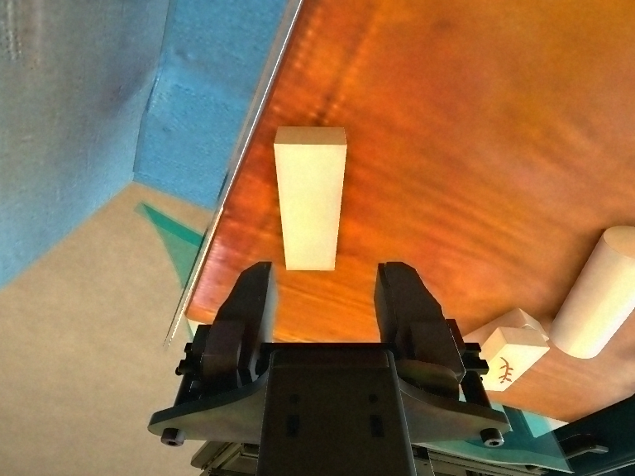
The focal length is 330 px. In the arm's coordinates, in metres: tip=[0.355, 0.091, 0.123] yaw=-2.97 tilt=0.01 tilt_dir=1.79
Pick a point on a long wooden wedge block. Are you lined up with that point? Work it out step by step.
Long wooden wedge block: at (309, 228)
Going straight down, the gripper lands at: (324, 223)
Error right in the image ≈ -0.008 m
Error up in the image ≈ -0.004 m
Image right, in the arm's axes = (cos(yaw), sin(yaw)) = (cos(-2.97), sin(-2.97)) = (-0.985, -0.171)
Image up, in the arm's axes = (-sin(yaw), cos(yaw)) = (0.171, -0.985)
Move = error right × image right + error up × image up = -0.008 × (-0.985, -0.171) + (-0.004) × (0.171, -0.985) = (0.007, 0.005) m
New position = tip + move = (0.355, 0.091) + (0.007, 0.005) = (0.362, 0.096) m
Length of the move = √(0.007² + 0.005²) = 0.009 m
Lined up (within 0.02 m)? 0.009 < 0.02, so yes
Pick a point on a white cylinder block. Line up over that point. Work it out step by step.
White cylinder block: at (598, 291)
Going straight down, the gripper lands at: (324, 223)
Error right in the image ≈ 0.156 m
Error up in the image ≈ -0.039 m
Image right, in the arm's axes = (cos(yaw), sin(yaw)) = (cos(-2.97), sin(-2.97)) = (-0.985, -0.171)
Image up, in the arm's axes = (-sin(yaw), cos(yaw)) = (0.171, -0.985)
Move = error right × image right + error up × image up = 0.156 × (-0.985, -0.171) + (-0.039) × (0.171, -0.985) = (-0.160, 0.012) m
New position = tip + move = (0.355, 0.091) + (-0.160, 0.012) = (0.195, 0.103) m
Length of the move = √((-0.160)² + 0.012²) = 0.160 m
Lined up before the move (within 0.02 m)? 0.160 ≥ 0.02, so no
